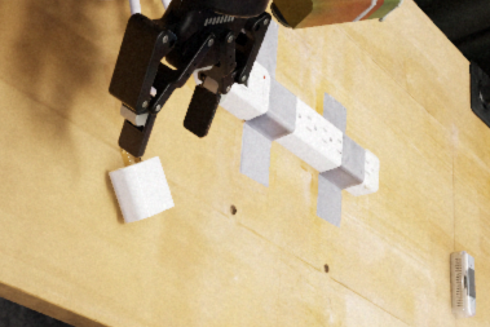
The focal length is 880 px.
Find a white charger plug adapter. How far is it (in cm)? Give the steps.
Location: (131, 191)
Opposite edges: (114, 189), (164, 172)
Size in the image = √((164 − 114)² + (189 − 172)²) = 53 px
Actual size ≈ 4.3 cm
Distance from the camera = focal length × actual size ÷ size in the image = 880 × 4.3 ÷ 53 = 71.4 cm
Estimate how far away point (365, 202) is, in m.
1.003
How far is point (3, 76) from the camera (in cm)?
63.1
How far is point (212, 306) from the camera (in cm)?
76.6
